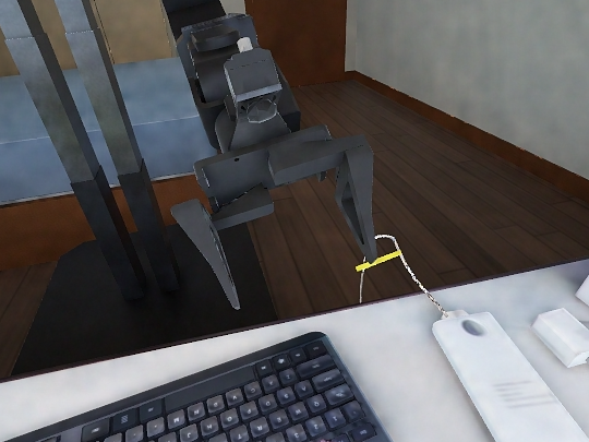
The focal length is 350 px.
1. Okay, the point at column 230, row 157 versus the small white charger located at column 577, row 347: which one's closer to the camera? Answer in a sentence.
Of the two, the point at column 230, row 157 and the small white charger located at column 577, row 347, the one nearest the camera is the point at column 230, row 157.
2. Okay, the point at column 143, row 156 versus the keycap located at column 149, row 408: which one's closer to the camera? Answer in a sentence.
Of the two, the point at column 143, row 156 and the keycap located at column 149, row 408, the one nearest the camera is the keycap located at column 149, row 408.
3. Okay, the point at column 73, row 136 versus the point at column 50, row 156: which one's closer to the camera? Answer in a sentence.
Of the two, the point at column 73, row 136 and the point at column 50, row 156, the one nearest the camera is the point at column 73, row 136.
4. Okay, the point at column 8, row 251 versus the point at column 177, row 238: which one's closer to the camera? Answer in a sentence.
Of the two, the point at column 8, row 251 and the point at column 177, row 238, the one nearest the camera is the point at column 177, row 238.
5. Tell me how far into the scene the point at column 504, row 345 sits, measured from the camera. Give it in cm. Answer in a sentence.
In camera coordinates, the point at column 504, row 345 has a depth of 36.4 cm.
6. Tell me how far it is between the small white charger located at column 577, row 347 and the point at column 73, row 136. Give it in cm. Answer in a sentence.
The direct distance between the small white charger located at column 577, row 347 and the point at column 73, row 136 works out to 83.9 cm.
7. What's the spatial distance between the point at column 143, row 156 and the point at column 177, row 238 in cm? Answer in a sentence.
The distance separating the point at column 143, row 156 and the point at column 177, row 238 is roughly 40.3 cm.
